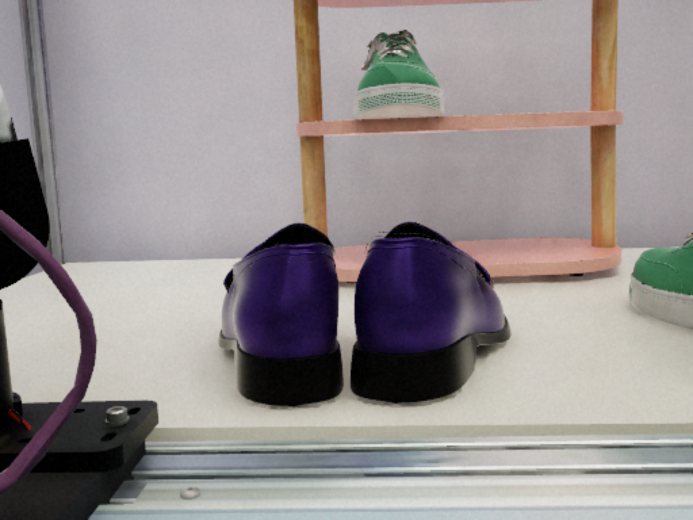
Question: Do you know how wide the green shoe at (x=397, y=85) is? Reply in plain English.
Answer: Around 7.8 cm, I'd say.

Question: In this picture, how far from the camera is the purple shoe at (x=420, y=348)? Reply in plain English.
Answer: Around 44.9 cm.

